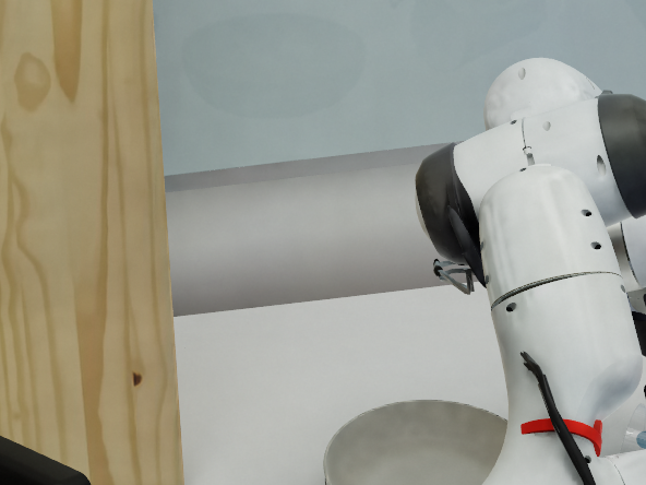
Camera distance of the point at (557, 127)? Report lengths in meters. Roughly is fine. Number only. 3.3
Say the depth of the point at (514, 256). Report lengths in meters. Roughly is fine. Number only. 3.2
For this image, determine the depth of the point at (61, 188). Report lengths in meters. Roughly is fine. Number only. 3.8
